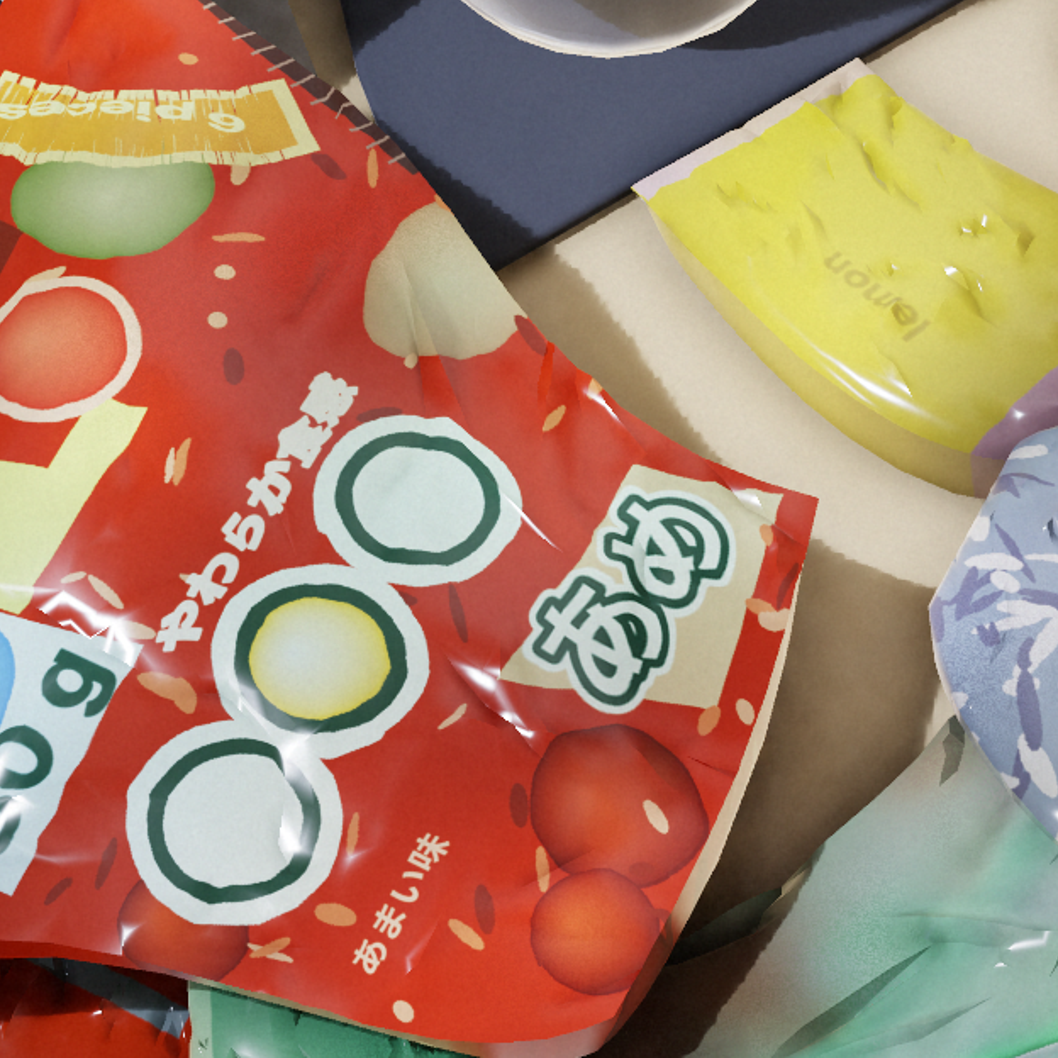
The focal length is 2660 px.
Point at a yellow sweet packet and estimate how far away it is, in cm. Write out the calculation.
Position in the image: (867, 322)
Endpoints: (846, 435), (1000, 162)
Apparent size = √((1000 − 846)² + (435 − 162)²) = 313 px
Actual size ≈ 5.8 cm
Distance = focal length × actual size ÷ apparent size = 2660 × 5.8 ÷ 313 = 49.3 cm
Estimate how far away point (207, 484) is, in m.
0.40
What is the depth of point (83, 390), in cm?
40.0
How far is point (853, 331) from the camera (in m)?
0.45
